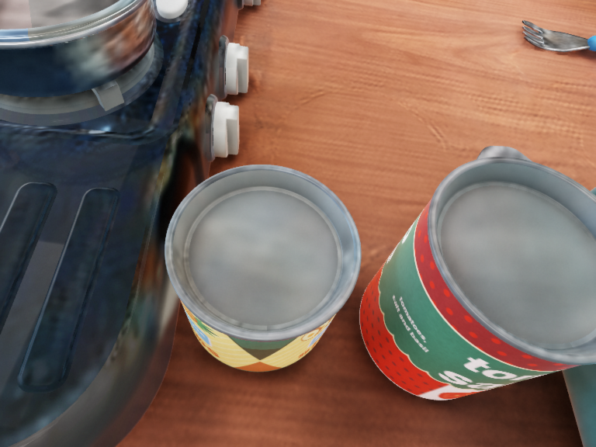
<question>Is the distance from the camera to the fork at (566, 43) smaller than the distance from the camera to the stove knob at (220, 132)? Write 1 for yes and 0 for no.</question>
<answer>0</answer>
<question>Which one is more distant from the lens: the silver pot at (116, 43) or the yellow can at (259, 299)?</question>
<answer>silver pot</answer>
<question>Give me the range from the camera to the spot at pixel (109, 328). I need it in mm. Leave out the unit.</question>
<answer>127</answer>
<question>Would you say the spot at pixel (351, 431) lies more than 200mm from where the camera is? Write 1 for yes and 0 for no.</question>
<answer>0</answer>
<question>From this vantage point, how far off is the spot at pixel (493, 1)? I need it in mm. Leave out the unit.</question>
<answer>339</answer>
<question>Is the spot at pixel (19, 440) more remote from the camera than the spot at pixel (455, 6)? Write 1 for yes and 0 for no.</question>
<answer>0</answer>
